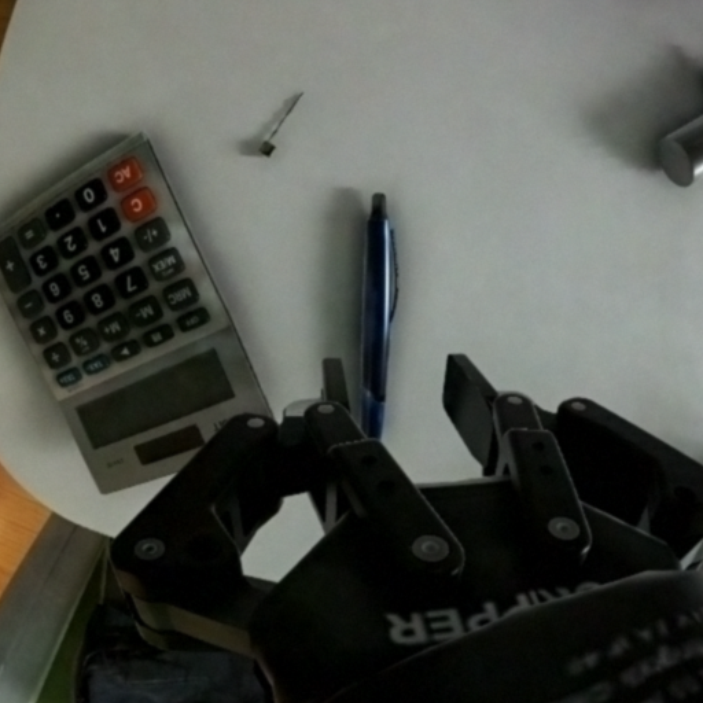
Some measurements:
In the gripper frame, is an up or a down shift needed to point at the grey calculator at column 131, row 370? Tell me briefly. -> It's down.
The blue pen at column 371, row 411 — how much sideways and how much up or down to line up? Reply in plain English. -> 2 mm left and 33 mm down in the end effector's frame.
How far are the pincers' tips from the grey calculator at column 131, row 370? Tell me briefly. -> The grey calculator at column 131, row 370 is 116 mm away.
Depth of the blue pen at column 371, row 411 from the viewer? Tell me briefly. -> 213 mm.
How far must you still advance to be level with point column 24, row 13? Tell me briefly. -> Roughly 49 mm.
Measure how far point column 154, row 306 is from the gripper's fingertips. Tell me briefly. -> It's 102 mm.
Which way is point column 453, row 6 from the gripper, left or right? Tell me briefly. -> The answer is right.
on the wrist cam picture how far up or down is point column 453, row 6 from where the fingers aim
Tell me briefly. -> Moving 152 mm up aligns it.
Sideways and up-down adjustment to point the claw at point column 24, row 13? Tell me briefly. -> Translate 167 mm left and 164 mm up.
